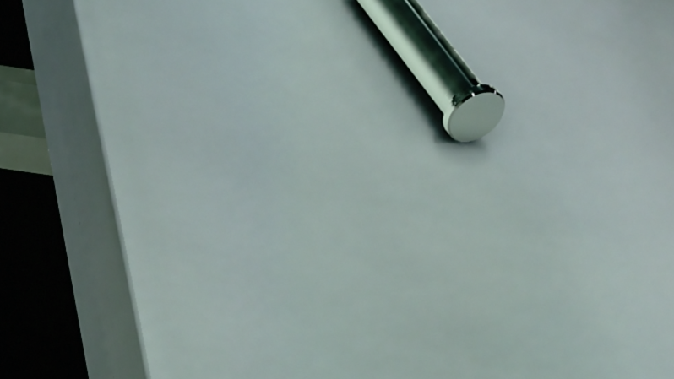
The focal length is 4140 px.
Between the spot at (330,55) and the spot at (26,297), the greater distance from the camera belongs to the spot at (26,297).
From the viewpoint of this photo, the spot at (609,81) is 105.7 centimeters away.
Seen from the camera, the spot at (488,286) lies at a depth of 95.7 centimeters.
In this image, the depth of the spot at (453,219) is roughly 97.4 centimeters.
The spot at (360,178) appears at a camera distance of 97.1 centimeters.
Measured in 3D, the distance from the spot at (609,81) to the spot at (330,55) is 8.5 centimeters.
